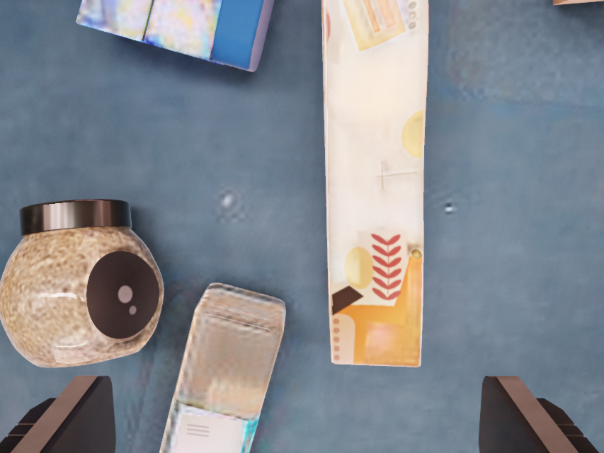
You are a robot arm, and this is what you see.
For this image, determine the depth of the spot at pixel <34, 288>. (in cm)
32.0

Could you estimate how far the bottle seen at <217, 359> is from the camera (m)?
0.366

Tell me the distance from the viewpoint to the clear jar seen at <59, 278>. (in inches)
12.6

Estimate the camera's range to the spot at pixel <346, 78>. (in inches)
11.7

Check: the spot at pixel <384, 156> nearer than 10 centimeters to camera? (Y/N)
N

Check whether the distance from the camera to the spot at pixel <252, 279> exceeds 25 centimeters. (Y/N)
Y

